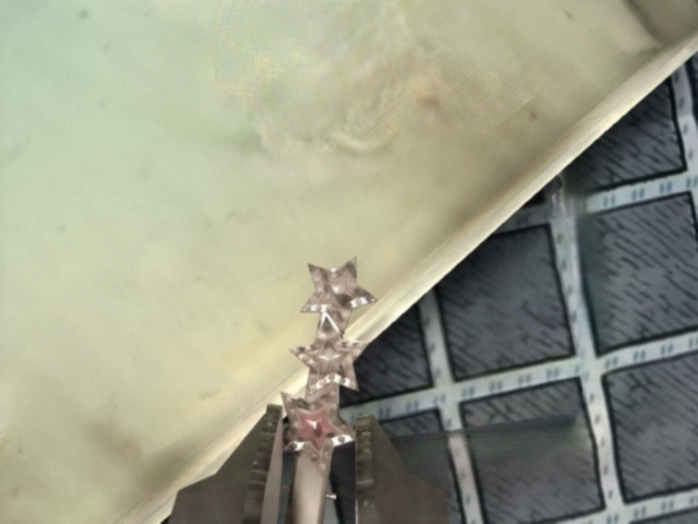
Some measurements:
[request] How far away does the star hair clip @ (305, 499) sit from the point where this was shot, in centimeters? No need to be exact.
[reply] Approximately 16 centimeters.
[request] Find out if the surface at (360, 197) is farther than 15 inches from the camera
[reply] Nope.
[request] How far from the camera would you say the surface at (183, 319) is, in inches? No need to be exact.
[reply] Approximately 9 inches.
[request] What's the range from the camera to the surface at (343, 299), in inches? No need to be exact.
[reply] Approximately 6 inches.
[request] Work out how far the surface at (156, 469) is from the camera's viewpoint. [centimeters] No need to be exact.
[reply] Approximately 22 centimeters.
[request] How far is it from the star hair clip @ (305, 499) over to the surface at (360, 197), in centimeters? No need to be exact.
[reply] Approximately 9 centimeters.
